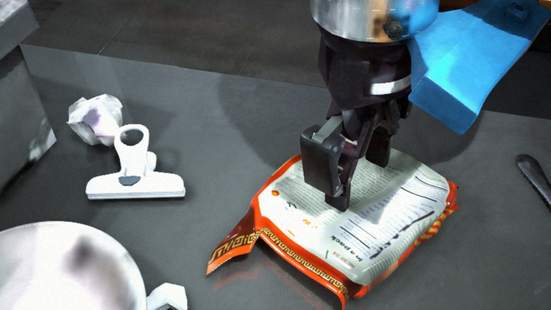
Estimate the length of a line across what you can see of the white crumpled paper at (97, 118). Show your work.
True size ≈ 5.6 cm
Edges: (69, 113), (121, 123)
Size in the image = √((121 - 69)² + (123 - 113)²) = 53 px
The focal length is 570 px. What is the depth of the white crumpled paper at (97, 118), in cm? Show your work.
Distance = focal length × true size / size in the image = 570 × 5.6 / 53 = 60.2 cm
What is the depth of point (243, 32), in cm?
231.4
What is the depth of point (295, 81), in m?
2.08
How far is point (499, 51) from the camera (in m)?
0.36
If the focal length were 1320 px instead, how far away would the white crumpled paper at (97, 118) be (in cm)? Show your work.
Distance = focal length × true size / size in the image = 1320 × 5.6 / 53 = 139.5 cm
